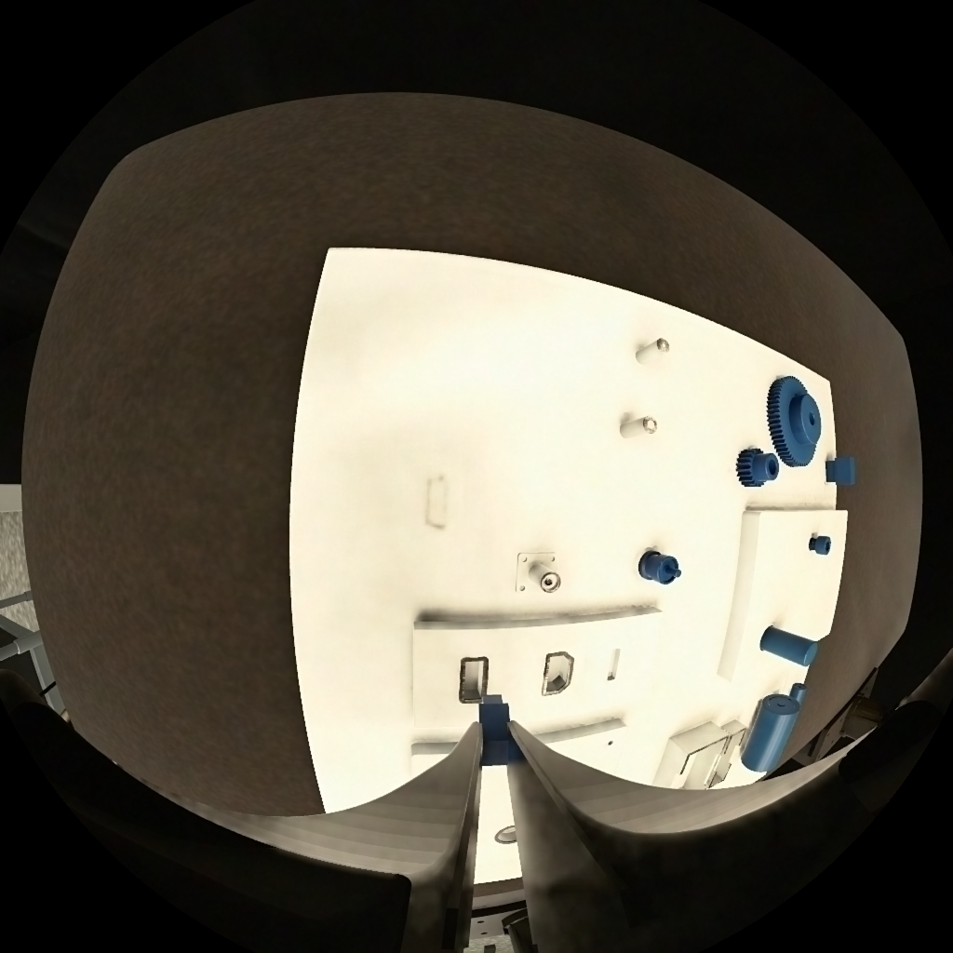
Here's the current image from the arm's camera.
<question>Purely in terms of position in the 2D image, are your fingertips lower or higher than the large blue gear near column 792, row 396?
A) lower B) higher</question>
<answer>A</answer>
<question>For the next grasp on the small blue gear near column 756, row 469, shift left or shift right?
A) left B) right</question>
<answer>B</answer>
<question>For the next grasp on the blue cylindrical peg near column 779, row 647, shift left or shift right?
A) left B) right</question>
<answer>B</answer>
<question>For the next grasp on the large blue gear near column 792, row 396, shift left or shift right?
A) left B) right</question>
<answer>B</answer>
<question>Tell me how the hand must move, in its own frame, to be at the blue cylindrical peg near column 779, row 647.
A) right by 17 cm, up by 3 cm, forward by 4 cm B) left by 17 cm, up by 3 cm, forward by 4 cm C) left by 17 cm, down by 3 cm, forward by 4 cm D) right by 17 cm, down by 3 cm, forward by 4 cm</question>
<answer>D</answer>
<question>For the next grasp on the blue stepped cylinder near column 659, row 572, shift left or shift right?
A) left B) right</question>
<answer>B</answer>
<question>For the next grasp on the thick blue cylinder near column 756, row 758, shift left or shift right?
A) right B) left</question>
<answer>A</answer>
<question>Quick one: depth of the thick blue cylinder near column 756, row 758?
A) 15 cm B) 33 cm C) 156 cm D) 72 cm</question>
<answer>A</answer>
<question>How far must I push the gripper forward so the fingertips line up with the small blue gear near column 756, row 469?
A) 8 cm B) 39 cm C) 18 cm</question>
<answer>A</answer>
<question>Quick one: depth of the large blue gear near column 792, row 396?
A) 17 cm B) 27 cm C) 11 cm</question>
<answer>A</answer>
